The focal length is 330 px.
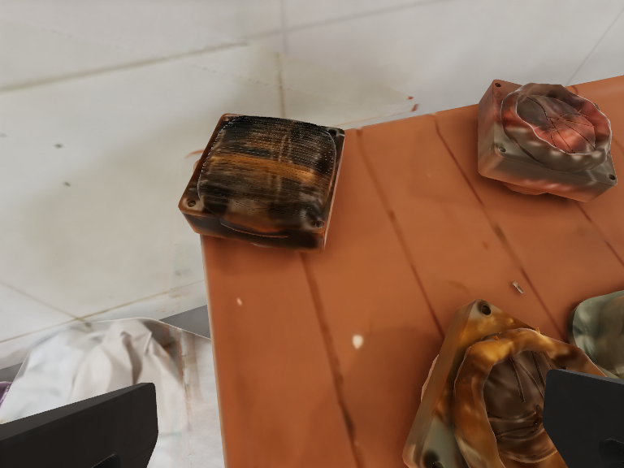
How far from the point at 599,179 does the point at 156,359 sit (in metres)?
0.488

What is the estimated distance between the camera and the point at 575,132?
205 millimetres

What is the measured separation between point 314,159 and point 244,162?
3.7 centimetres

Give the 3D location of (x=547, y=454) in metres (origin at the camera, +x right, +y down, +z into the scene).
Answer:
(0.083, 0.078, 0.117)

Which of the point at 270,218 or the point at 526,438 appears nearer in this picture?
the point at 526,438

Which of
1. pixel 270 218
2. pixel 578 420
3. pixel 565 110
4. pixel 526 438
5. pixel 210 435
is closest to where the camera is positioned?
pixel 578 420

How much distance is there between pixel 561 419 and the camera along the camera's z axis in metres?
0.071

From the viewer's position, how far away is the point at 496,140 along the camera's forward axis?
20.3cm

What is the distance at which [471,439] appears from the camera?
0.385 ft

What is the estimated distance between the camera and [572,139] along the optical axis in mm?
201

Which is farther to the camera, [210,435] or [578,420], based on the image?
[210,435]

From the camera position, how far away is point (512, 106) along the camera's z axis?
0.677 ft

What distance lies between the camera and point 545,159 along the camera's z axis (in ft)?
0.638

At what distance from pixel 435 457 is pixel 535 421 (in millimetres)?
40

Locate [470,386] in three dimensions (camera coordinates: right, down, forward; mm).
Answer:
(60, 58, 126)

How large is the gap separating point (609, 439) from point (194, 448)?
490 mm

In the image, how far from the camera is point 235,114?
21.0cm
